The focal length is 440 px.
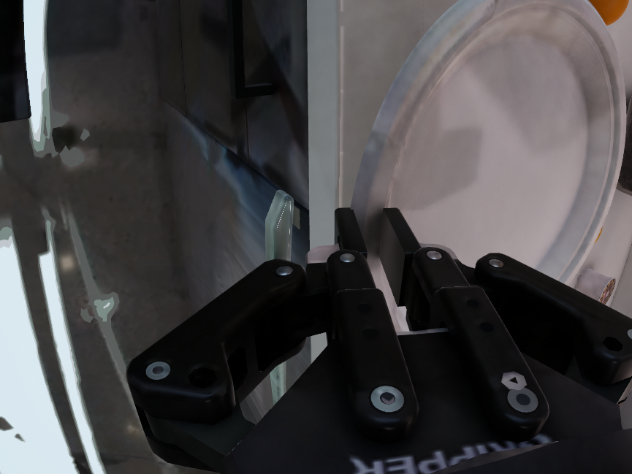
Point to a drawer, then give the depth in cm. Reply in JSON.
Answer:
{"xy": [170, 81], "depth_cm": 77.8}

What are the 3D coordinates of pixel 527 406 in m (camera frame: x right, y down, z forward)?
(0.038, 0.031, 0.070)

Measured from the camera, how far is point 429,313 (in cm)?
13.1

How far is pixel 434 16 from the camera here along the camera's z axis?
25.8 cm

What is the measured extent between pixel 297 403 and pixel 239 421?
0.013 m

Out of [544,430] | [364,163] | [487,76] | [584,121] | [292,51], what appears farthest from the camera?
[292,51]

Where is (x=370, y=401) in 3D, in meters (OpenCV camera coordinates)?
(0.010, 0.029, 0.074)

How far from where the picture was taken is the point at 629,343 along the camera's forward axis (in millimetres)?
88

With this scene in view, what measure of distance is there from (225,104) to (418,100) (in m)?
0.373

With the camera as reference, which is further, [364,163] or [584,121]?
[584,121]

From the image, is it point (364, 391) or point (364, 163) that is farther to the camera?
point (364, 163)

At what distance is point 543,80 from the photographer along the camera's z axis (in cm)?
20.6

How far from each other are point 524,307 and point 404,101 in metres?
0.081

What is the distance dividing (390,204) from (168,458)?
13.8cm

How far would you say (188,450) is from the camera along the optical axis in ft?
0.277

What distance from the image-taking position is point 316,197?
1.001ft

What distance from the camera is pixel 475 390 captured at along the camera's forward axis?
81 mm

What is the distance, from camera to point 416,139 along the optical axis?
0.601 ft
